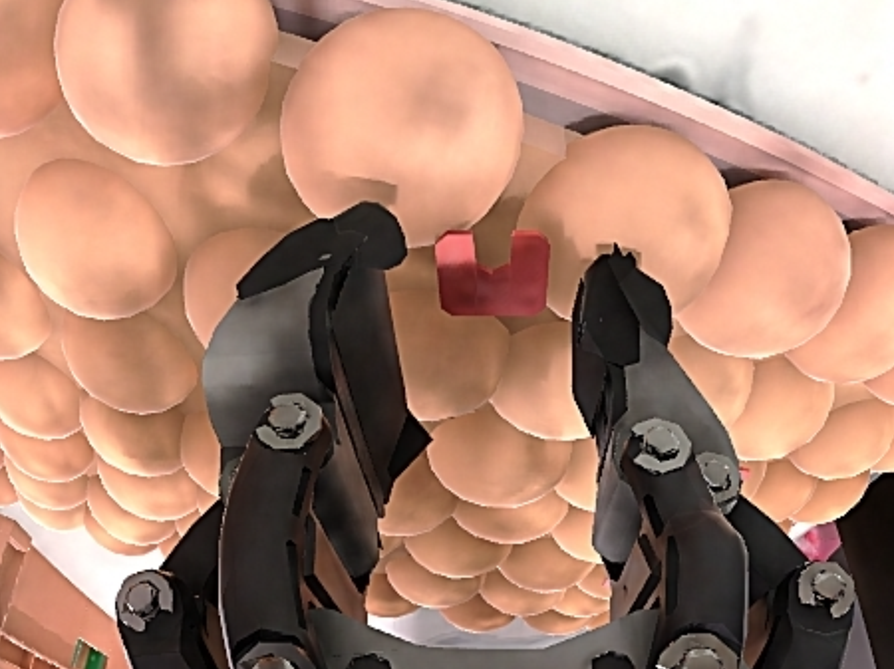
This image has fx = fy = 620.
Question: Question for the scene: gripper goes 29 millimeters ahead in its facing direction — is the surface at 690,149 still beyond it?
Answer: Nope

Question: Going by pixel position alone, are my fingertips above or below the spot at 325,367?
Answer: In the picture, the fingertips are above the spot at 325,367.

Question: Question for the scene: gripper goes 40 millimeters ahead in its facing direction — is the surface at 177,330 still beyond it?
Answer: Nope

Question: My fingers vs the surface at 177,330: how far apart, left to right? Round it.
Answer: I need to move sideways to line up with the surface at 177,330, and the move is 9 centimeters to the left.

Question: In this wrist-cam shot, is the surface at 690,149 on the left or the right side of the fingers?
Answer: In this image, the surface at 690,149 sits on the gripper's right.

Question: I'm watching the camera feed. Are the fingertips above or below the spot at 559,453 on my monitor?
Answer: The fingertips appear above the spot at 559,453 in the image.

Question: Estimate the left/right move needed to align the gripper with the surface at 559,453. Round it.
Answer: The left-right offset of the surface at 559,453 with respect to the end effector is 2 centimeters to the right.

